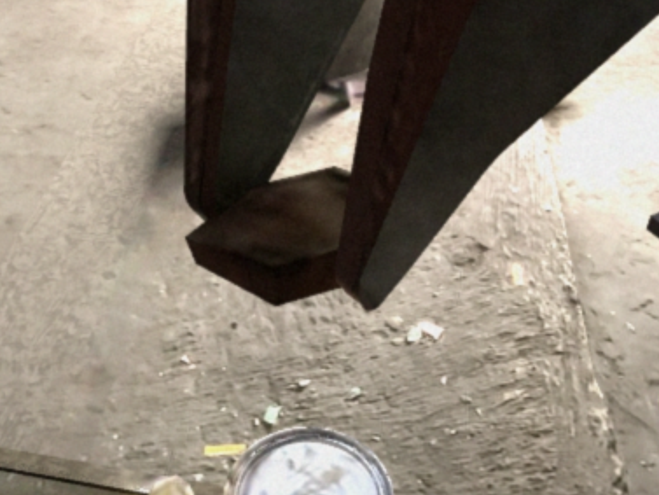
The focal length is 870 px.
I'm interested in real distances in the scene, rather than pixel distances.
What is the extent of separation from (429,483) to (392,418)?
121mm

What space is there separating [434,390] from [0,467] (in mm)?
976

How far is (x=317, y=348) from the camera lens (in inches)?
56.65

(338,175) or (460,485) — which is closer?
(338,175)

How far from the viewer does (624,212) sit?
76.42 inches

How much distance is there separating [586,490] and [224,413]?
1.736 feet

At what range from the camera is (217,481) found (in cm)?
123.3

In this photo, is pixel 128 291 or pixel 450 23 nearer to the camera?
pixel 450 23

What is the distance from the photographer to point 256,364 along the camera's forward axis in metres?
1.42

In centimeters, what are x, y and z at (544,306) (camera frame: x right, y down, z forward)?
(37.0, 10.2, 152.7)

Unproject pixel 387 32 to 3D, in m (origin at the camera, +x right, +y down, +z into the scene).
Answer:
(0.007, -0.025, 0.100)

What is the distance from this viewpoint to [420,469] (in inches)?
49.32

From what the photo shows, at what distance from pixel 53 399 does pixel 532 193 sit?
3.357 ft

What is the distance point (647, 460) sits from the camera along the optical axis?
1397mm

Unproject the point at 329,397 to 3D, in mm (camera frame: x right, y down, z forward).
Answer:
(-1, 231, 1354)

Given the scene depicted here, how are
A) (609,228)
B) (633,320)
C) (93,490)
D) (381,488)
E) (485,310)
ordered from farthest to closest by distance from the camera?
(609,228) > (633,320) > (485,310) > (93,490) > (381,488)

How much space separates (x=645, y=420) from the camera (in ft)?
4.79

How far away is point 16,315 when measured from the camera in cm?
149.9

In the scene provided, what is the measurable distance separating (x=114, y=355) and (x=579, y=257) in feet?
3.10

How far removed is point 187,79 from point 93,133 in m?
1.96

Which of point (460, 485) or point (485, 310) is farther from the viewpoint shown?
point (485, 310)

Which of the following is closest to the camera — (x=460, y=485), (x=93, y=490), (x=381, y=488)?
(x=381, y=488)

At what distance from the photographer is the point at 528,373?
140.1 centimetres
